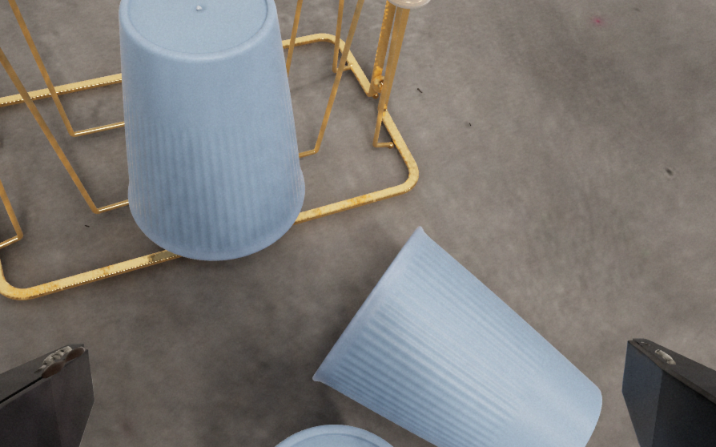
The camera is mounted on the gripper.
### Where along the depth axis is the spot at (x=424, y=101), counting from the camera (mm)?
Maybe 447 millimetres.

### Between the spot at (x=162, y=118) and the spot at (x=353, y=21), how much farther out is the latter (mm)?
The spot at (x=353, y=21) sits 55 millimetres further back.

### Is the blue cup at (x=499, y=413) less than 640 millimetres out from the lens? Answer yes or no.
Yes.

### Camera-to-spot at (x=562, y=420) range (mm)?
284 millimetres or so.

